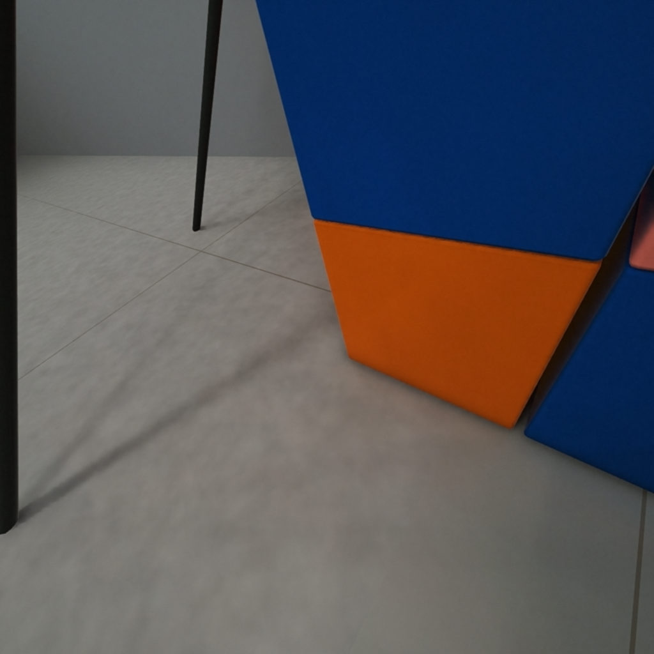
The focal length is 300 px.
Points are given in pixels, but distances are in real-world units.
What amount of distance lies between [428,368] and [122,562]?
0.270 metres

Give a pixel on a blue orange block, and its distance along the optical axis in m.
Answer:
(420,320), 0.197 m

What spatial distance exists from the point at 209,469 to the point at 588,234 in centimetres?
28.9

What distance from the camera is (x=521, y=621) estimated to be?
15.7cm

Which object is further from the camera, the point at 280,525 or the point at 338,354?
the point at 338,354

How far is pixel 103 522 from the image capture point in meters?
0.240

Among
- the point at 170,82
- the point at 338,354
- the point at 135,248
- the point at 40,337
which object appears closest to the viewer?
the point at 338,354

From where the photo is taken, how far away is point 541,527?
181 millimetres

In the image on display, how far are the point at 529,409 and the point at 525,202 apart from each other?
18.0 cm

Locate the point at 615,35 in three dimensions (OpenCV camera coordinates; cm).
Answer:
(7.6, -7.7, 7.8)

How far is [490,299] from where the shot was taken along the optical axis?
15.4 centimetres

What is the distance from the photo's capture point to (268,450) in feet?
0.827

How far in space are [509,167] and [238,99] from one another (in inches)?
36.64

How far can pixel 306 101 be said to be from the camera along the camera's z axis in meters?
0.140

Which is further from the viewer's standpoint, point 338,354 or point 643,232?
point 338,354

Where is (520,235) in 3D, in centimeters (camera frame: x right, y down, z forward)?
(8.2, -3.9, 12.5)

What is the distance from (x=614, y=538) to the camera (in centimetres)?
17.1

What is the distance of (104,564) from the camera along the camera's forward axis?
0.718 feet
